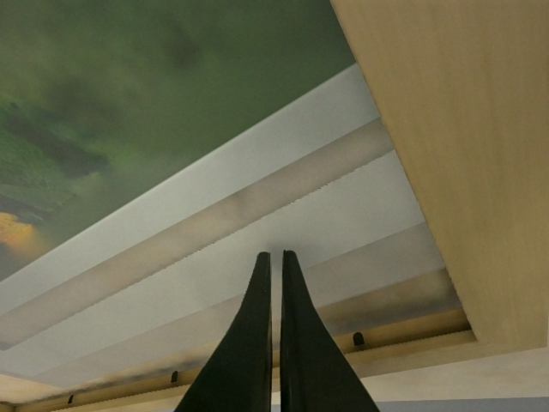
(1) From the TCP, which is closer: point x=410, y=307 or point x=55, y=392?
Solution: point x=410, y=307
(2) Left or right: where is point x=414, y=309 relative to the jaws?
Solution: right
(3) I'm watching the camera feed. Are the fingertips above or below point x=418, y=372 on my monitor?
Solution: above
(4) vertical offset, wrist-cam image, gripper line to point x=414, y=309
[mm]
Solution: 40 millimeters down
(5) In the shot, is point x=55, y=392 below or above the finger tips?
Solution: below
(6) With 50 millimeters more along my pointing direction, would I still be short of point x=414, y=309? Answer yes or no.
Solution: no
